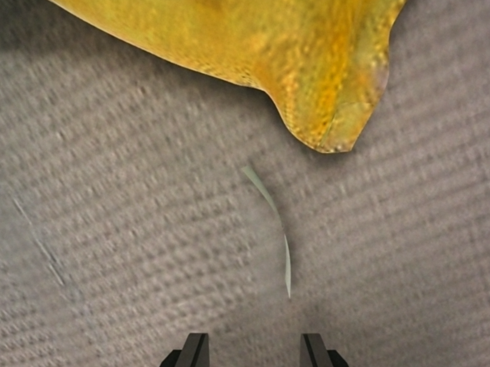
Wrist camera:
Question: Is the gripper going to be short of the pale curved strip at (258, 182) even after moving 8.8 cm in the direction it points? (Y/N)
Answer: N.

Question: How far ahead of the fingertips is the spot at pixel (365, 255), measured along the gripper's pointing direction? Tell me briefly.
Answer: The spot at pixel (365, 255): 5.0 cm.

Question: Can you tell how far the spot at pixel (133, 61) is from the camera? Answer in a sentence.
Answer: I'd estimate 10.6 cm.

